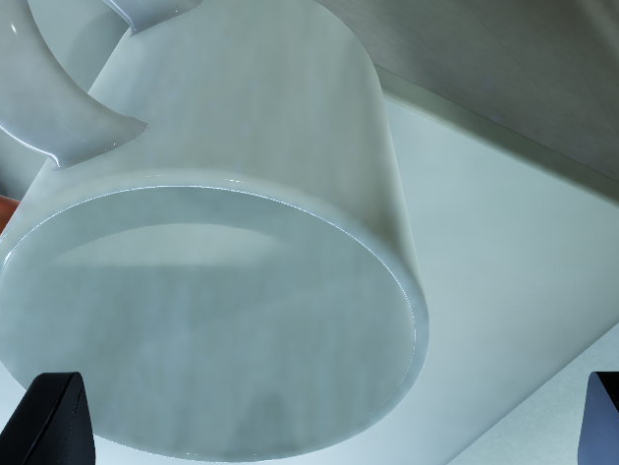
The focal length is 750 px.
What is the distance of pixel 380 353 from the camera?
0.179 meters

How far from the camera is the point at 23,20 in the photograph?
11.8cm

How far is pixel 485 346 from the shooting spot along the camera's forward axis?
0.314 m

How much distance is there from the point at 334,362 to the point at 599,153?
179mm

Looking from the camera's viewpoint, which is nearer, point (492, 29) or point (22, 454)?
point (22, 454)

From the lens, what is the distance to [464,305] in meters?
0.297

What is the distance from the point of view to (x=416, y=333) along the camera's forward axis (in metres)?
0.152

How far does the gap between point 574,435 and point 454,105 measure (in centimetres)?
14.9

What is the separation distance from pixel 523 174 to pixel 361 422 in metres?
0.116

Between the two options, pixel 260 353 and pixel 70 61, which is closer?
pixel 260 353

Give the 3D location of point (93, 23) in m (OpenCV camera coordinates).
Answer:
(-0.063, -0.061, 0.218)

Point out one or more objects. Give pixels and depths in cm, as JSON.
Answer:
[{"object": "white mug", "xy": [203, 189], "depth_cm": 24.3}]

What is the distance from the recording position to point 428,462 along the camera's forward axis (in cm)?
37.8

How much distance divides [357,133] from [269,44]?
0.030 metres

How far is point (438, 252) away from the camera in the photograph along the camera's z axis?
0.277 m

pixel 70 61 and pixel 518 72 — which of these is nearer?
pixel 70 61

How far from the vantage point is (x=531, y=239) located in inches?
10.68

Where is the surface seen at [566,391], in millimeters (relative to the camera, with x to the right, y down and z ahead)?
(109, 68, 316)
